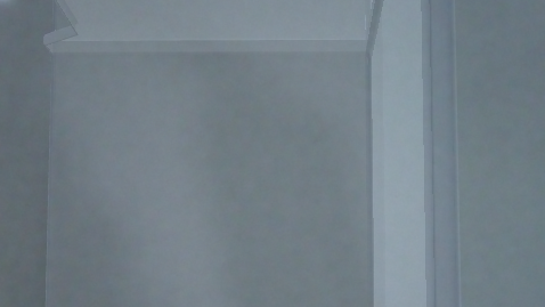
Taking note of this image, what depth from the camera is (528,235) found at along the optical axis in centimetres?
20.8

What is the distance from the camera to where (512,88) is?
0.698 ft

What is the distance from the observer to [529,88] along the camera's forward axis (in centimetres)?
21.3

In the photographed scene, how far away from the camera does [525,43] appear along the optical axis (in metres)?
0.214

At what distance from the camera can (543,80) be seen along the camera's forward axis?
8.39 inches

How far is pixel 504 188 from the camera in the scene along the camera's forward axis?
8.26 inches

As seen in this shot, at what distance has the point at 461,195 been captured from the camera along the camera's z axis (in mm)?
210
